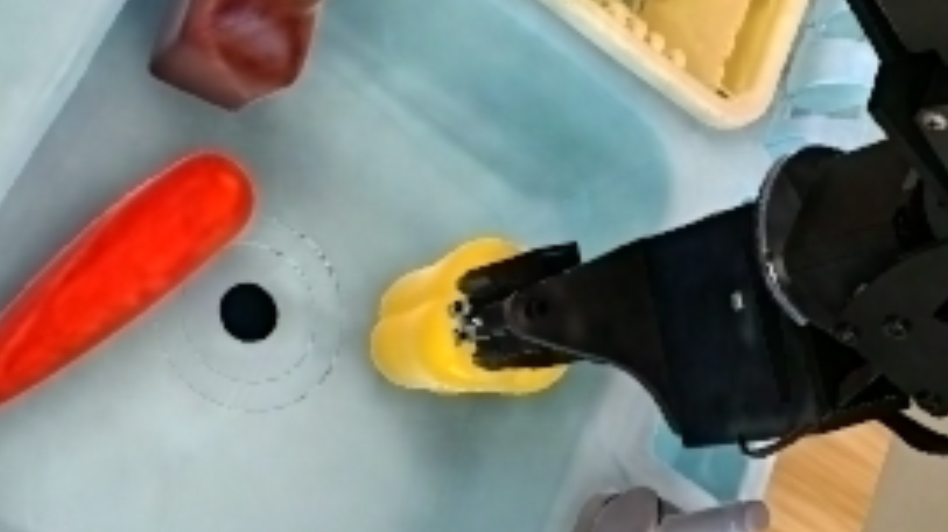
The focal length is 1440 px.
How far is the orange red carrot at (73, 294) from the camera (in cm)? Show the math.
Physical size ~ 2.5 cm
Endpoints: (49, 264), (108, 338)
Size in pixels = sqrt((108 - 49)**2 + (338 - 264)**2) = 95 px
Distance = focal length * physical size / size in pixels = 1440 * 2.5 / 95 = 37.9 cm
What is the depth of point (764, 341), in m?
0.299
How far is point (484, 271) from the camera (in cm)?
35.1
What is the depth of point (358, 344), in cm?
44.3
